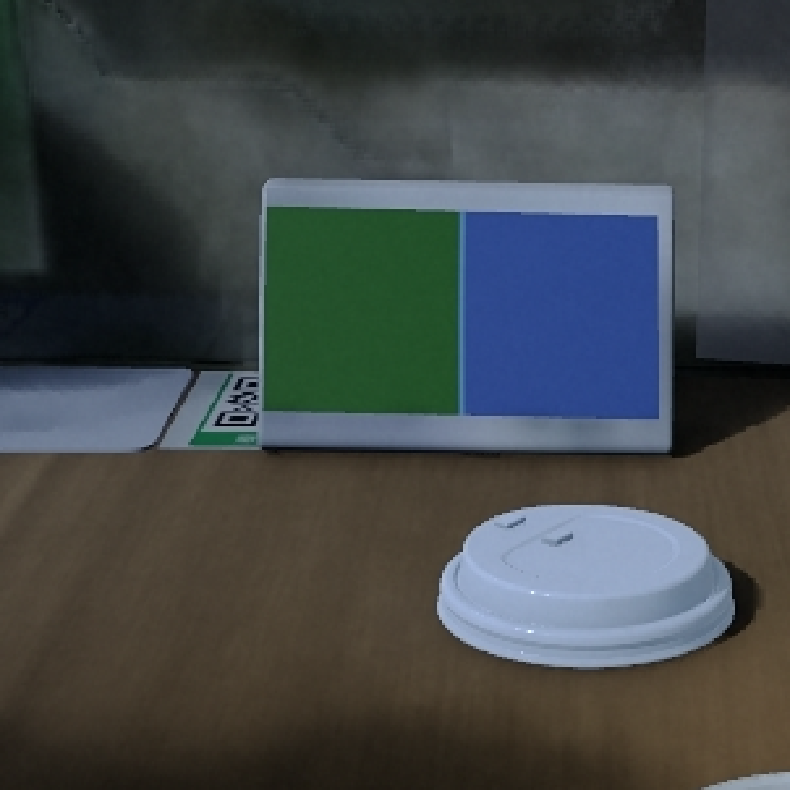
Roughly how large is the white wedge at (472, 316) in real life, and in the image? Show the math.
Actual size ≈ 13.6 cm
Endpoints: (259, 314), (674, 319)
Apparent size = √((674 − 259)² + (319 − 314)²) = 415 px
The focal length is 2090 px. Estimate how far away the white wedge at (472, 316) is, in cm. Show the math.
Depth = focal length × actual size ÷ apparent size = 2090 × 13.6 ÷ 415 = 68.5 cm
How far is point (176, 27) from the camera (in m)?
0.72
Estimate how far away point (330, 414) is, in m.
0.68
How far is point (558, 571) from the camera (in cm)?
55.5
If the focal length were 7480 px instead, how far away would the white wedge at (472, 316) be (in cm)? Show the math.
Depth = focal length × actual size ÷ apparent size = 7480 × 13.6 ÷ 415 = 245.1 cm
